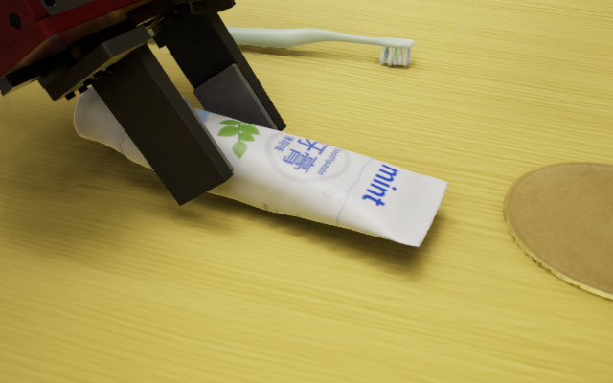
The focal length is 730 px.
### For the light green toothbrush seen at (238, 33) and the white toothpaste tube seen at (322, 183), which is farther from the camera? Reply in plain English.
Between the light green toothbrush seen at (238, 33) and the white toothpaste tube seen at (322, 183), the one lying at greater depth is the light green toothbrush.

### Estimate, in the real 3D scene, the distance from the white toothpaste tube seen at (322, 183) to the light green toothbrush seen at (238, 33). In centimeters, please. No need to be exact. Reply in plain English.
Taking depth into account, the white toothpaste tube seen at (322, 183) and the light green toothbrush seen at (238, 33) are 19 cm apart.

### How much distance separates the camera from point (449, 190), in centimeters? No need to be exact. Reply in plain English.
As far as I can tell, point (449, 190) is 34 cm from the camera.

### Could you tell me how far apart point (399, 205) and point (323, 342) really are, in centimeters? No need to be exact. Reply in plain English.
The distance separating point (399, 205) and point (323, 342) is roughly 7 cm.

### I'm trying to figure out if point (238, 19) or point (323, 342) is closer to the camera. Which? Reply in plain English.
Comparing point (238, 19) and point (323, 342), the smaller distance from the camera belongs to point (323, 342).

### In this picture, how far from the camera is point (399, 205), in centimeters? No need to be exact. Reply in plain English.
As far as I can tell, point (399, 205) is 29 cm from the camera.

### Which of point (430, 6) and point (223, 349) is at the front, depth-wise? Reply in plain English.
Looking at point (430, 6) and point (223, 349), what sits nearer the lens is point (223, 349).

